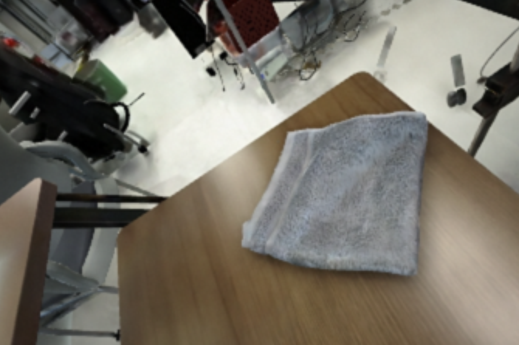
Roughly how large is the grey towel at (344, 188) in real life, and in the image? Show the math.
Actual size ≈ 16.2 cm
Endpoints: (269, 183), (421, 194)
Apparent size = √((421 - 269)² + (194 - 183)²) = 152 px
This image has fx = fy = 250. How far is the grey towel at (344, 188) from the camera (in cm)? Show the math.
Distance from the camera = focal length × actual size / apparent size = 250 × 16.2 / 152 = 26.6 cm
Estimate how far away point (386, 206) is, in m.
0.233
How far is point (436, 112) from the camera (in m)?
1.059
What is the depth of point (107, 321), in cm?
126.9
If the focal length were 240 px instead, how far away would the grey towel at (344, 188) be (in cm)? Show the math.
Distance from the camera = focal length × actual size / apparent size = 240 × 16.2 / 152 = 25.6 cm
